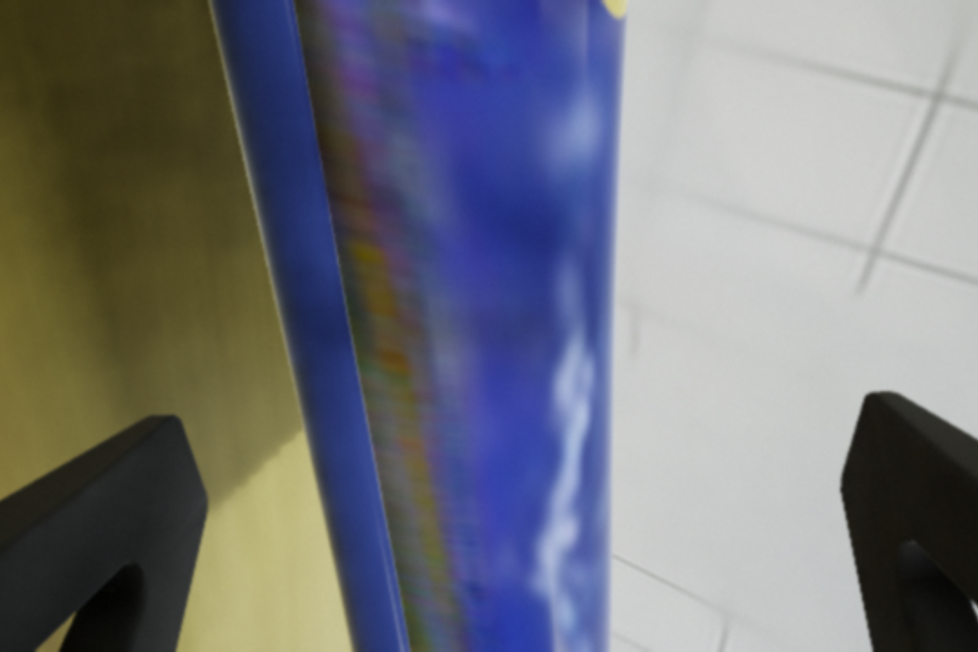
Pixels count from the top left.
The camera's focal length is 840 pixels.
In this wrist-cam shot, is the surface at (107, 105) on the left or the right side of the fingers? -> left
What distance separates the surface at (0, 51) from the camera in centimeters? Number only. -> 14.7
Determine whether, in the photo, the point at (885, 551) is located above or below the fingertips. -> below
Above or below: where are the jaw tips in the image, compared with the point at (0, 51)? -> below
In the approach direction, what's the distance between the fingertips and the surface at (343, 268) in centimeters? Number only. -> 1.5
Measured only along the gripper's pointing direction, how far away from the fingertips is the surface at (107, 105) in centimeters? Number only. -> 10.0
